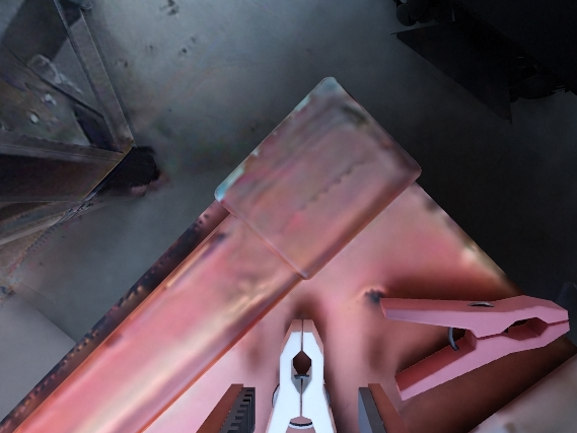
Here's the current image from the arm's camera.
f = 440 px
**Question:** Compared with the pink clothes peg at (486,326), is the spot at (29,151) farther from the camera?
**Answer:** Yes.

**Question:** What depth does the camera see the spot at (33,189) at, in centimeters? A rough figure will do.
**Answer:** It's 53 cm away.

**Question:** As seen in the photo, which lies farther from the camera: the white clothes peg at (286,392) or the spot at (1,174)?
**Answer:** My answer is the spot at (1,174).

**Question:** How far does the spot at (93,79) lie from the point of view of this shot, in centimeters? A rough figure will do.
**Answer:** Estimated at 67 cm.

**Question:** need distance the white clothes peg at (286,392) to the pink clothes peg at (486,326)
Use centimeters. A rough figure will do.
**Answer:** It's about 6 cm.

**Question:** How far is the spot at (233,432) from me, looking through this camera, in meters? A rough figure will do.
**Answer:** Roughly 0.10 m from the viewpoint.

